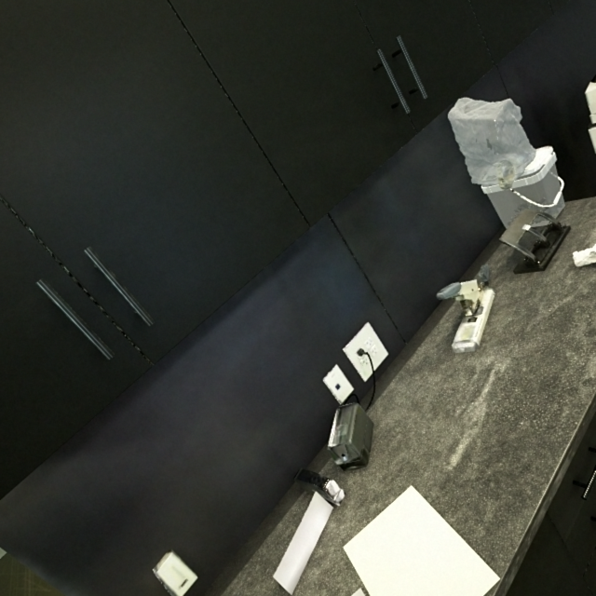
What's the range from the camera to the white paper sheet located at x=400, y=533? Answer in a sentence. From where the picture was taken, the white paper sheet located at x=400, y=533 is about 952 mm away.
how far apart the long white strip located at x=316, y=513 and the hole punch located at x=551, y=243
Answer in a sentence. The distance separating the long white strip located at x=316, y=513 and the hole punch located at x=551, y=243 is roughly 1207 mm.
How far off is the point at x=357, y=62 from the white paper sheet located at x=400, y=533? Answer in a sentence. From the white paper sheet located at x=400, y=533 to the point at x=357, y=62 it is 1083 mm.
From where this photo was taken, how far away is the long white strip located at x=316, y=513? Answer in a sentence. The camera sees the long white strip located at x=316, y=513 at a depth of 1085 mm.
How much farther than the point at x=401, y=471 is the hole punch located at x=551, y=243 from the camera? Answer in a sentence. The hole punch located at x=551, y=243 is more remote from the camera than the point at x=401, y=471 by 404 mm.
